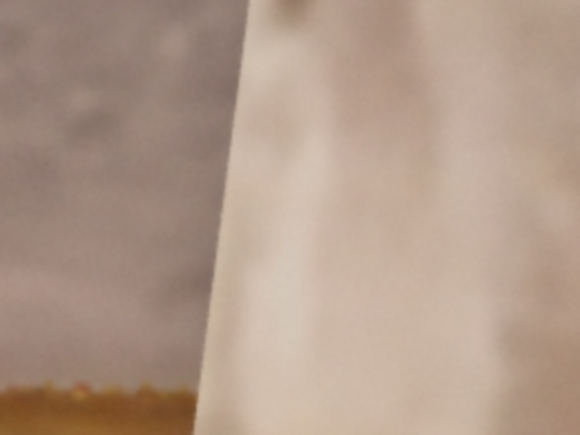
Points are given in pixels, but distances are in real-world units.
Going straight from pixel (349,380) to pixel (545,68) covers 3 centimeters.
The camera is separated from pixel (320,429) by 51 centimeters.
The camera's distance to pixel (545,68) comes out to 52 centimeters.
